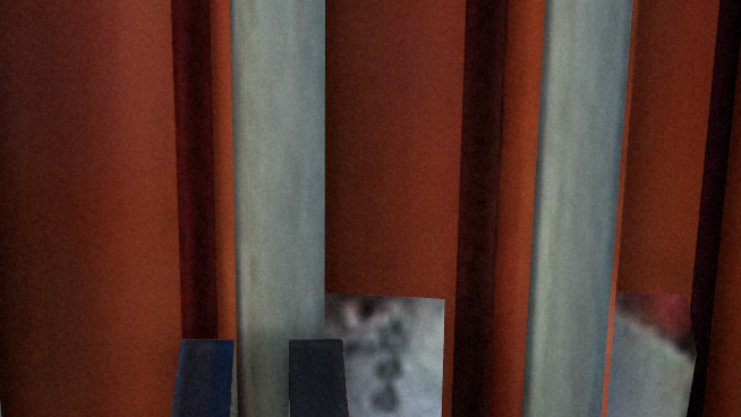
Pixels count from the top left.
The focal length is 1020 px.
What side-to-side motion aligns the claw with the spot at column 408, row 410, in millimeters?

Roughly 24 mm to the right for the spot at column 408, row 410.

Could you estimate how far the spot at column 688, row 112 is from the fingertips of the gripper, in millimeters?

About 88 mm from the spot at column 688, row 112.

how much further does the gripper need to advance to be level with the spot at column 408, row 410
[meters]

Estimated 0.020 m.

